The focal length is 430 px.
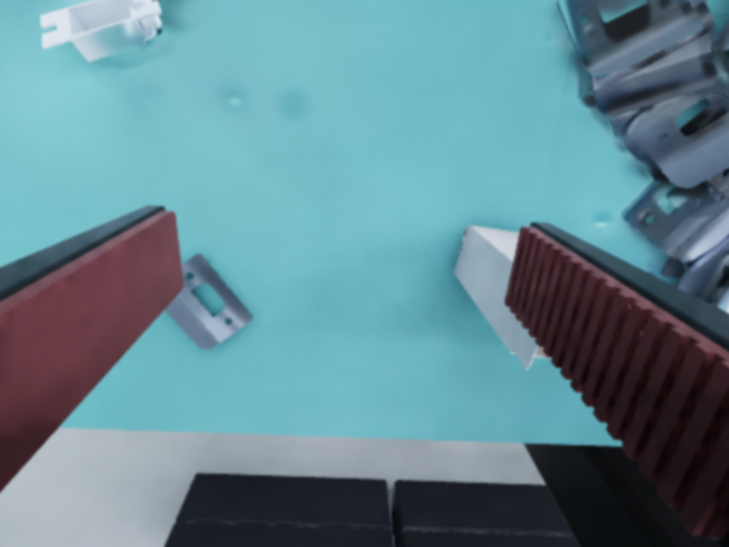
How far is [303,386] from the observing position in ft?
1.053

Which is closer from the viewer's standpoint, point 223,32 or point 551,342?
point 551,342

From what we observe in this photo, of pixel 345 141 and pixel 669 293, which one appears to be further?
pixel 345 141

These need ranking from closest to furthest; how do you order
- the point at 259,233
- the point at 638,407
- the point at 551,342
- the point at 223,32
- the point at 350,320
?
the point at 638,407 → the point at 551,342 → the point at 223,32 → the point at 259,233 → the point at 350,320

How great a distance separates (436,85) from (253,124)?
0.364ft

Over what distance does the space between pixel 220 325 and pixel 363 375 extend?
0.113 m

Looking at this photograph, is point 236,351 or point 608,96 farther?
point 236,351

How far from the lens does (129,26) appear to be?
21.8 cm

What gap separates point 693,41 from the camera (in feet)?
0.815

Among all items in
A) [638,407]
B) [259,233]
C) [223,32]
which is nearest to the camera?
[638,407]

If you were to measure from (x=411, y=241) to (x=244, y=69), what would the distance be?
0.145 m

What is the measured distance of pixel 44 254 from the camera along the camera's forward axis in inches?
2.66

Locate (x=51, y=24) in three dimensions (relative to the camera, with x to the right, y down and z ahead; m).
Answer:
(-0.163, -0.128, 0.217)

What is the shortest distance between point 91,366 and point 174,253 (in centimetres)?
4.1

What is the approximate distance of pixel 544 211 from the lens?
11.18 inches

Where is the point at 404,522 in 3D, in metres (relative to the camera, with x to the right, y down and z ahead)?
(0.106, 0.687, 1.147)

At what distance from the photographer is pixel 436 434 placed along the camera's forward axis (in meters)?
0.340

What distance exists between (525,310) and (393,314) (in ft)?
0.662

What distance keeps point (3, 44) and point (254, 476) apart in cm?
128.0

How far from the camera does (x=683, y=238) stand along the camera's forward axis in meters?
0.283

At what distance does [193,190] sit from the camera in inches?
10.63

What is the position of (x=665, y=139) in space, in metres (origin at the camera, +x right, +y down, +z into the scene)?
(0.175, -0.077, 0.266)

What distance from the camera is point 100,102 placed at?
0.251m
